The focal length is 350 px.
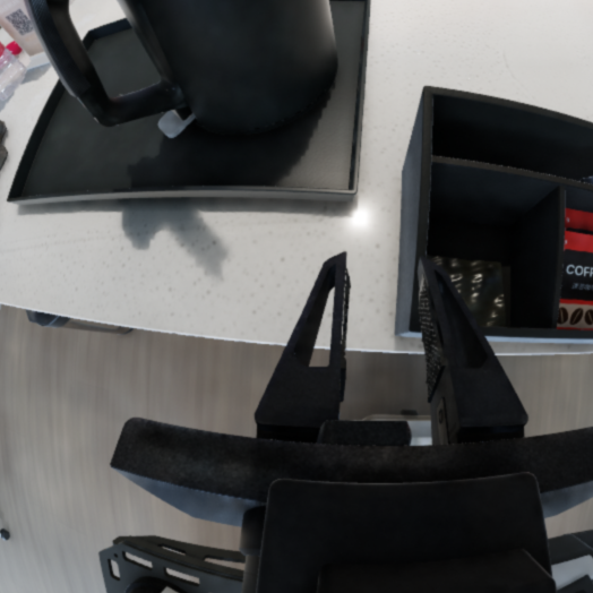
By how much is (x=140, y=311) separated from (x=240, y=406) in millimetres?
900

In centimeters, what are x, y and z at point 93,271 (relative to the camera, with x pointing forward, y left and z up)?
(24.9, 16.6, 1.8)

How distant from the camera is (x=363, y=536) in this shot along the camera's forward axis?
3.4cm

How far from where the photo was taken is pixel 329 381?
7.4cm

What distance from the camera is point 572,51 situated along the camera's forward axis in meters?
0.21

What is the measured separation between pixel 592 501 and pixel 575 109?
1.41 m

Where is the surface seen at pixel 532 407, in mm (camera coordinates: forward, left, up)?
(907, -758, -381)

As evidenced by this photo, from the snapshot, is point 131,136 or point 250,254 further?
point 131,136

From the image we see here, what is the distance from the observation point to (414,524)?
34 mm

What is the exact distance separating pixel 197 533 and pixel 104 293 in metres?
1.18

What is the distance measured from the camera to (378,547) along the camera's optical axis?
3.3cm

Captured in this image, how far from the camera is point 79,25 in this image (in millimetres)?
332

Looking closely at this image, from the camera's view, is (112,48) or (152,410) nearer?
(112,48)

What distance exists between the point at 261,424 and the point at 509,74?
0.33 meters

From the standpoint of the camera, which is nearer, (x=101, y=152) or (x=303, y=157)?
(x=303, y=157)

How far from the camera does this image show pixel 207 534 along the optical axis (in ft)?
3.35

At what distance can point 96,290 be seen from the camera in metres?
0.25
